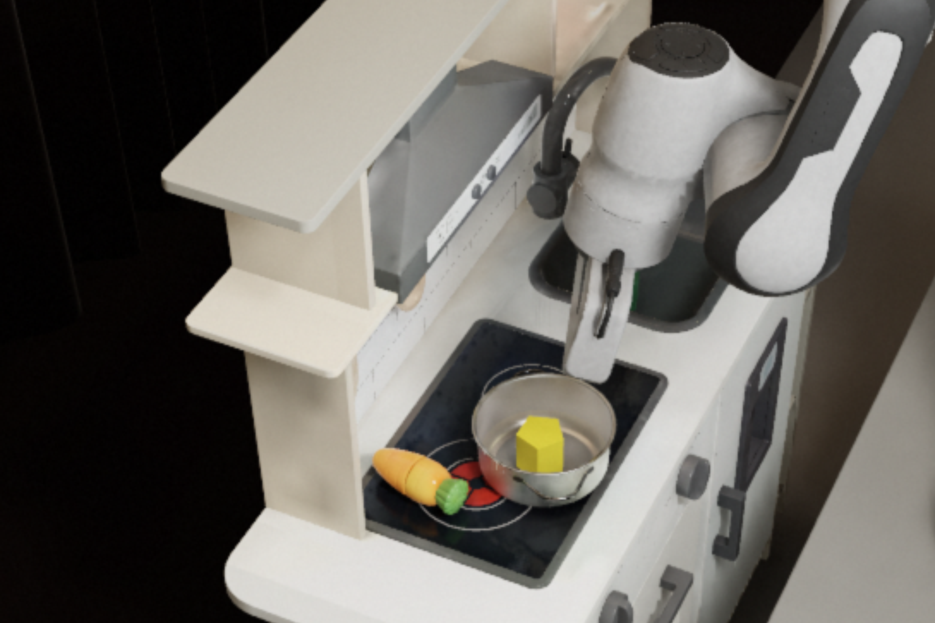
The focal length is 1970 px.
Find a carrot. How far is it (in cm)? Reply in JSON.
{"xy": [431, 489], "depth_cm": 162.3}
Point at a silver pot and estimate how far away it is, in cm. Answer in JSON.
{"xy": [592, 436], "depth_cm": 169.9}
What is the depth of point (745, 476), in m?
2.013
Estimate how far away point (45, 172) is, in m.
2.451
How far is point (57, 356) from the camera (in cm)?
257.9
